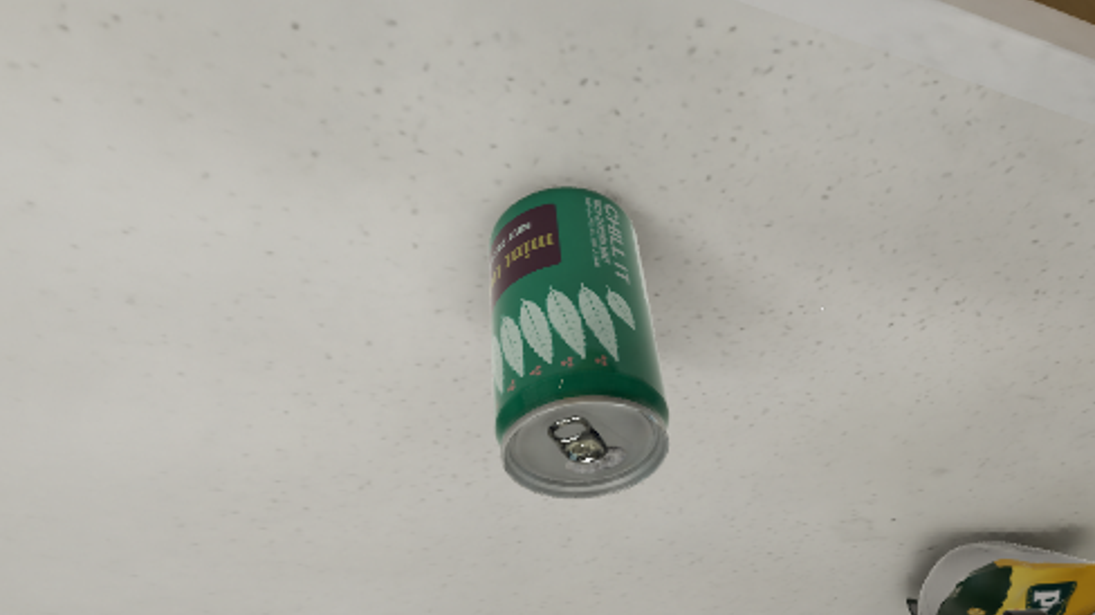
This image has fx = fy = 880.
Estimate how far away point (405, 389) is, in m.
0.412
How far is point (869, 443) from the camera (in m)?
0.480
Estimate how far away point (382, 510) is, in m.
0.493
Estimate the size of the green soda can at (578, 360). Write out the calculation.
Real span: about 11.2 cm
Opposite edges: (572, 186), (584, 498)
Span in pixels = sqrt((584 - 572)^2 + (498 - 186)^2) = 312 px
